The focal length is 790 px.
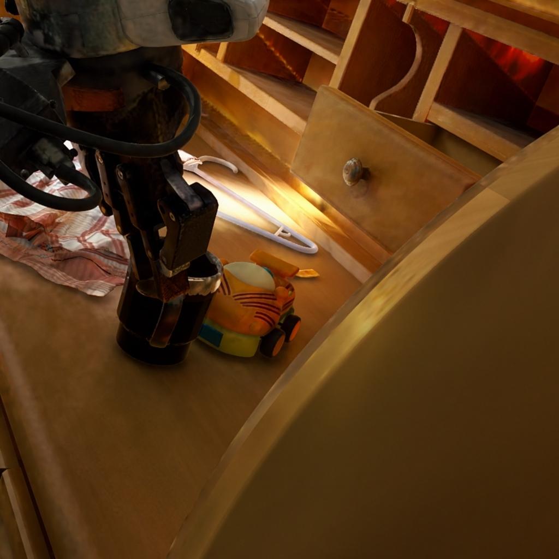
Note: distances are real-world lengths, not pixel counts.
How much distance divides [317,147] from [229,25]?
0.299 m

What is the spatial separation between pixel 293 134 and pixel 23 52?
80.0 cm

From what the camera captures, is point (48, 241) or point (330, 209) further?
point (330, 209)

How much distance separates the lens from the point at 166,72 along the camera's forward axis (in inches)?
15.52

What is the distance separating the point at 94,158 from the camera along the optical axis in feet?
1.677

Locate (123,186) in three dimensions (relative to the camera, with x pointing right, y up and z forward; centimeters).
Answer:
(-9.2, 5.4, 46.3)

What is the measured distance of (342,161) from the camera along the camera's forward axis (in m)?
0.647

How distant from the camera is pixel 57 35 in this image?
15.14 inches

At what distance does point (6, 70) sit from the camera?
372 millimetres

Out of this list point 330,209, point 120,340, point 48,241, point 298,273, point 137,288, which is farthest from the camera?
point 330,209

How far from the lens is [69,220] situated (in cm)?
81.1

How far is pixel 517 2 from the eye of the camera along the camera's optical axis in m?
0.594

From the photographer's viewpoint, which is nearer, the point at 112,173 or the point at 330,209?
the point at 112,173

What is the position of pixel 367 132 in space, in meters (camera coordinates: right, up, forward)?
(0.070, 0.116, 0.623)

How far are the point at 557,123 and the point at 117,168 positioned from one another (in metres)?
0.506

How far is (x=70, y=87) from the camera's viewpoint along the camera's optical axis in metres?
0.406

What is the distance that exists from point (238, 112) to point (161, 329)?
79.1cm
